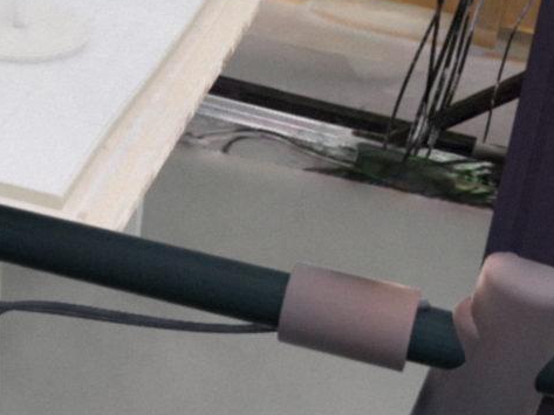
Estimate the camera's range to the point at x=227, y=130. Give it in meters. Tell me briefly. 3.40 m or so.
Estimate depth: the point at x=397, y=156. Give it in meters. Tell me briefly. It's 3.36 m away.
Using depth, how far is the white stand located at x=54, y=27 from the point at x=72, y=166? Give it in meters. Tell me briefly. I'd say 0.40 m.
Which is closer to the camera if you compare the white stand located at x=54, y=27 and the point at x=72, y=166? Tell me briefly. The point at x=72, y=166 is nearer.
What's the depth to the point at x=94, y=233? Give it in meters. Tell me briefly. About 1.14 m from the camera.
